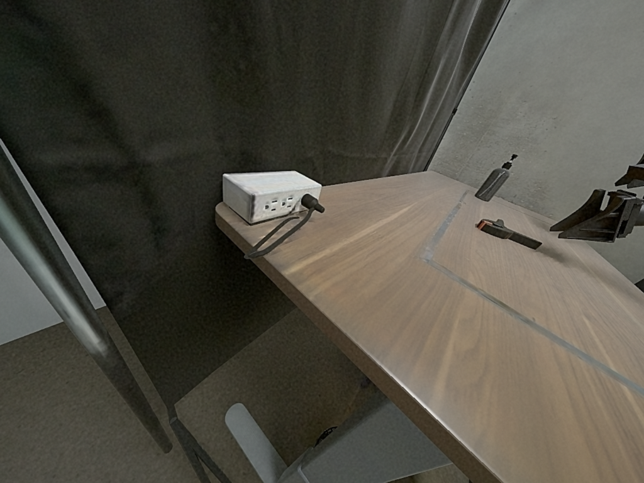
Quick one: depth of the white power outlet box at (x=263, y=200)? Tell me briefly.

The camera is 263 mm from the white power outlet box at (x=263, y=200).

How much more depth does the soap dispenser at (x=492, y=186) have than point (x=161, y=146)? Tell me briefly.

That's about 717 mm.

Along the viewing direction, how far away is the big clip at (x=488, y=227)? Tell me briefly.

537 mm from the camera.

Looking at this photo, what's the depth of point (x=503, y=9)? Tell me briefly.

927 mm from the camera.

Can you see whether point (x=560, y=206) or point (x=630, y=232) is farther from the camera? Tell me briefly.

Looks like point (x=560, y=206).

Tell me how far into the scene point (x=73, y=38) sits, measured from the camera. Tell me briefly.

130 mm from the camera.

Which object lies further away from the lens, point (x=344, y=183) or point (x=326, y=480)? Tell me briefly.

That's point (x=344, y=183).

